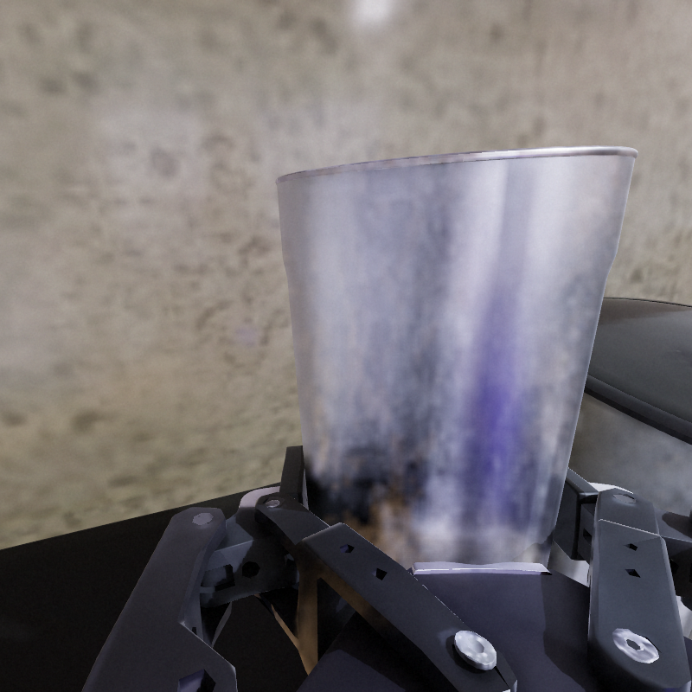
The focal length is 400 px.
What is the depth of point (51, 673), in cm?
16.6
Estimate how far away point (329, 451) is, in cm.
10.3
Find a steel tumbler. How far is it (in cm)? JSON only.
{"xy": [467, 356], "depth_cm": 7.7}
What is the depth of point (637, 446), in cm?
15.5
